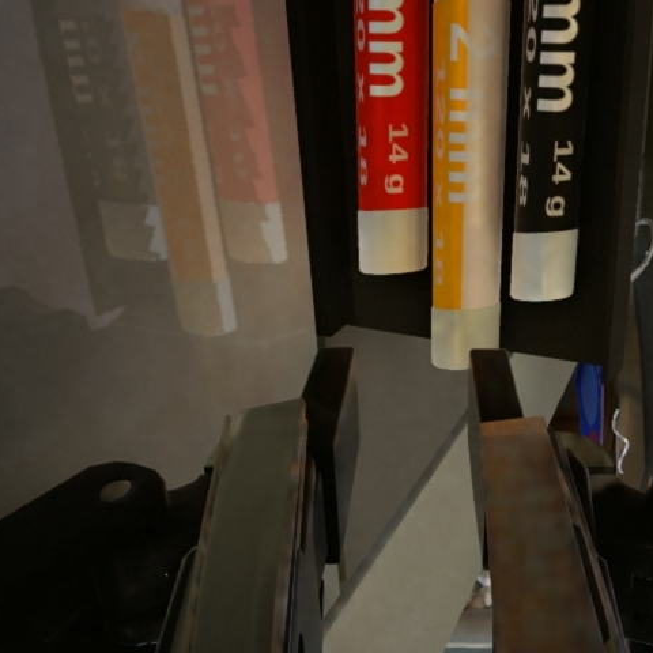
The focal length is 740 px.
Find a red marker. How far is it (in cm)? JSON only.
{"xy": [392, 97], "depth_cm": 16.8}
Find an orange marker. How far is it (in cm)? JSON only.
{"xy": [475, 196], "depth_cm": 16.9}
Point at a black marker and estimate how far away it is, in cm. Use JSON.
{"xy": [547, 245], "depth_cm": 16.4}
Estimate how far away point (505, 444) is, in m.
0.09
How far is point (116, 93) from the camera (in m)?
0.12
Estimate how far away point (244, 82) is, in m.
0.16
